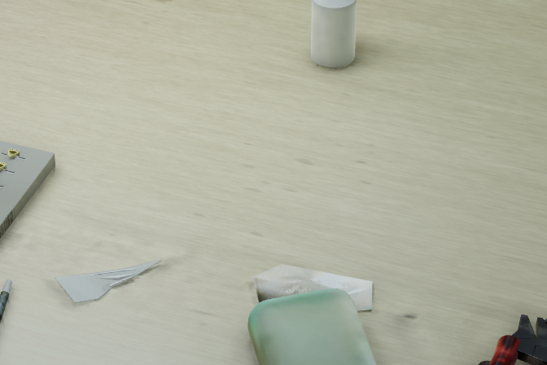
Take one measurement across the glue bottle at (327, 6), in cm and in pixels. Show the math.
True size: about 3.5 cm
Opposite edges: (311, 6), (356, 7)
Size in pixels = sqrt((356 - 311)^2 + (7 - 6)^2) = 45 px
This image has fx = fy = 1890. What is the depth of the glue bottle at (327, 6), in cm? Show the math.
Distance = focal length * true size / size in pixels = 1890 * 3.5 / 45 = 147.0 cm
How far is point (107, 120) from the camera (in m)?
1.502
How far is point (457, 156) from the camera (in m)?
1.444
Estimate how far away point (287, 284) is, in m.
1.336
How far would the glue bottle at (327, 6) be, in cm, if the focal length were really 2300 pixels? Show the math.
Distance = focal length * true size / size in pixels = 2300 * 3.5 / 45 = 178.9 cm
